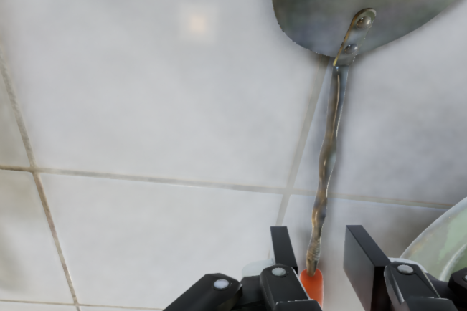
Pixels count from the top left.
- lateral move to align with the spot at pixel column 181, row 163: Left by 5.8cm
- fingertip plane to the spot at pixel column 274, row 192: 1.5cm
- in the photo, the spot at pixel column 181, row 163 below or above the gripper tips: Above
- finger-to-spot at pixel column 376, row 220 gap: 4.0cm
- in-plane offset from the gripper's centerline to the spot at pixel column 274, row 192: Left by 1.8cm / up by 2.0cm
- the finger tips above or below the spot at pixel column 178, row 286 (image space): Above
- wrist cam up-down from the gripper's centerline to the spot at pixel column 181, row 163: Up by 3.6cm
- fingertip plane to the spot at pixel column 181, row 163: 0.7cm
